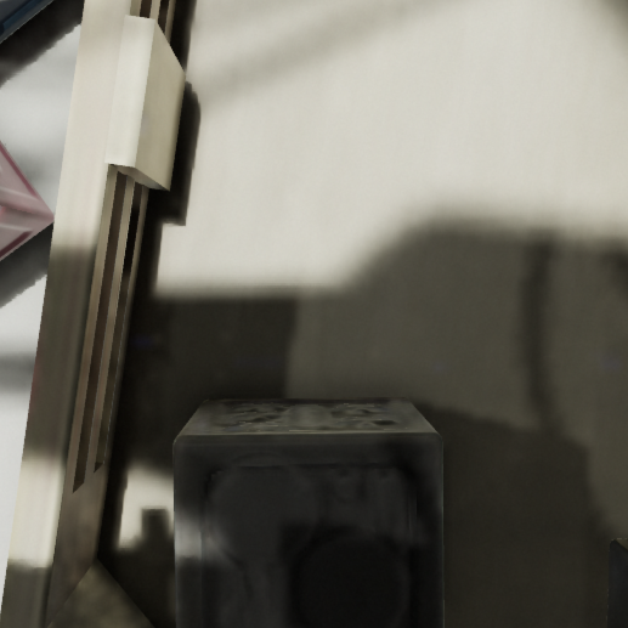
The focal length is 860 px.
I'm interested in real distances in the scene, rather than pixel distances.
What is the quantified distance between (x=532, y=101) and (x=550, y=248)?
0.123 ft

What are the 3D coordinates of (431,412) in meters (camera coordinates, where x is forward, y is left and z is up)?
(0.223, -0.030, -0.025)

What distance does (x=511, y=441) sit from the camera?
0.733 feet

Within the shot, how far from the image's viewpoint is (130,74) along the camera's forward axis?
0.559 feet

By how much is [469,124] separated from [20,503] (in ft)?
0.46

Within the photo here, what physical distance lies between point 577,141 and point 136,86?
11.4 cm

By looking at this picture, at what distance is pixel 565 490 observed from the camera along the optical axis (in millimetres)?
224

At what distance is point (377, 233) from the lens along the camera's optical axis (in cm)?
22.0

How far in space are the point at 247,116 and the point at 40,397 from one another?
0.294ft

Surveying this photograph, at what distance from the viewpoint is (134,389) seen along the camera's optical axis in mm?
221

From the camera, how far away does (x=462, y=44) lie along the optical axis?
21.9 cm

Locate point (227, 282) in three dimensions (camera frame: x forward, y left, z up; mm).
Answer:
(220, 22, 8)

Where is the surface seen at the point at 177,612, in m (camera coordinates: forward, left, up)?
(0.170, 0.027, -0.059)

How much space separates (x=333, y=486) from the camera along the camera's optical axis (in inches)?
6.68

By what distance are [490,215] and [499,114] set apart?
0.03m

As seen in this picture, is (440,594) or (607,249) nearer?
(440,594)

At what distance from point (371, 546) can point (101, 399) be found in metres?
0.07

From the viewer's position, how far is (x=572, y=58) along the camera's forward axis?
0.22 m

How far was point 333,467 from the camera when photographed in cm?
17.0

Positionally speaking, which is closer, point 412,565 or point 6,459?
point 412,565
